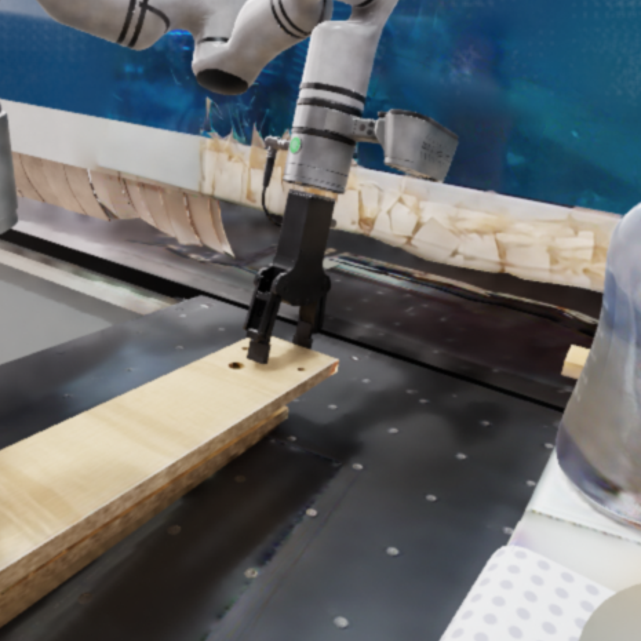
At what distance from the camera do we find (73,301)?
1268mm

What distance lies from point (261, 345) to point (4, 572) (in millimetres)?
262

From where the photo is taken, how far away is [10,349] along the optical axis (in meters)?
1.43

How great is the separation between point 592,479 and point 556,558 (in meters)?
0.06

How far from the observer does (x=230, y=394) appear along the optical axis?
496mm

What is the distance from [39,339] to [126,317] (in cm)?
28.6

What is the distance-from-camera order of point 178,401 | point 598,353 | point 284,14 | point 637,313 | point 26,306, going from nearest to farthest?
1. point 637,313
2. point 598,353
3. point 178,401
4. point 284,14
5. point 26,306

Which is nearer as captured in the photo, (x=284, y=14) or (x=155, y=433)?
(x=155, y=433)

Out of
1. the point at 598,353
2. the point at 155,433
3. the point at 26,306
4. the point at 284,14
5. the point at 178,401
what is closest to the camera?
the point at 598,353

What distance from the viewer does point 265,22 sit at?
57.9cm

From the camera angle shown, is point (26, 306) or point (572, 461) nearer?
point (572, 461)

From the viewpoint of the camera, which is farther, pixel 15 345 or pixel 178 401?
pixel 15 345

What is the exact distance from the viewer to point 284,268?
1.747ft

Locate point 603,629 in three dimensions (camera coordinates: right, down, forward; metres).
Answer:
(0.135, 0.147, 0.304)

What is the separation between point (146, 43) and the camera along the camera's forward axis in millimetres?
623

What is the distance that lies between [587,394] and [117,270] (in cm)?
89.5

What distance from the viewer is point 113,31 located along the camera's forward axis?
60.4 cm

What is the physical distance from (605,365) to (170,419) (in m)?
0.29

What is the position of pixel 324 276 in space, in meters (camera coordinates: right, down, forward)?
(0.004, -0.041, 0.578)

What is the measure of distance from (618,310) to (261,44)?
42.7cm

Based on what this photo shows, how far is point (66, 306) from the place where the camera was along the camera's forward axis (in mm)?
1284

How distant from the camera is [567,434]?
40.9 centimetres

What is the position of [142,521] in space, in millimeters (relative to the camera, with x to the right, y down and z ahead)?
(-138, 156, 504)
